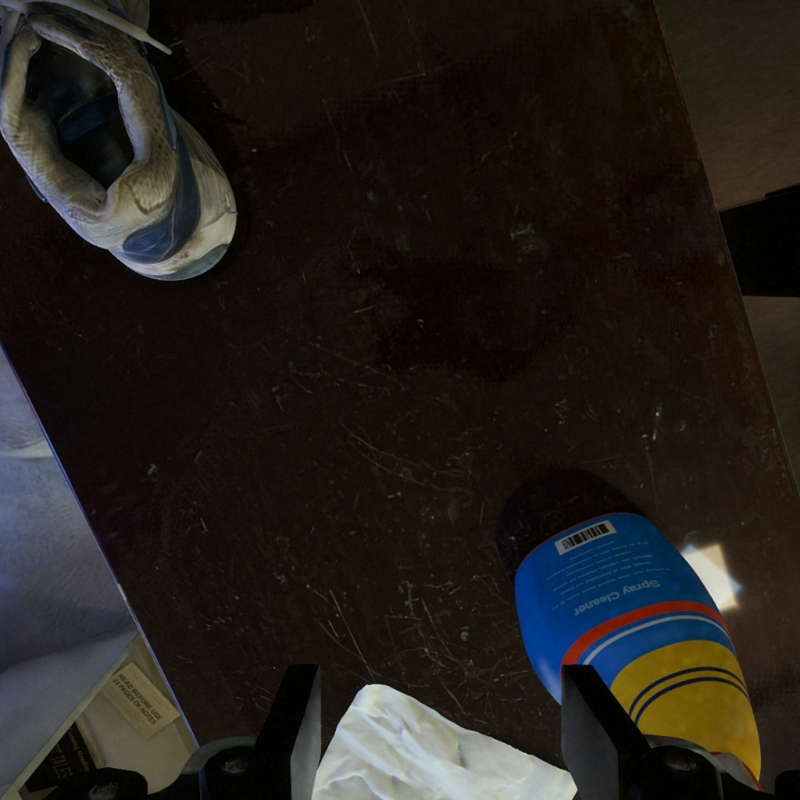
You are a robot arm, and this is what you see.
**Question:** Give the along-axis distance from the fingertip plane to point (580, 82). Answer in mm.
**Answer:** 246

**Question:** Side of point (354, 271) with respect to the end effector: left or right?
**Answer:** left

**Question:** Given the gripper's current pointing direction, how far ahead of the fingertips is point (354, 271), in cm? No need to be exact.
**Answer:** 27

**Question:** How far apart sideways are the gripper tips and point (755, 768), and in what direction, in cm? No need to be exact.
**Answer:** right: 13

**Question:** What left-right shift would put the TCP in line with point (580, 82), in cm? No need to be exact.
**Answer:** right: 10

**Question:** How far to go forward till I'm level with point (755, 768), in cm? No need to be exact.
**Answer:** 10

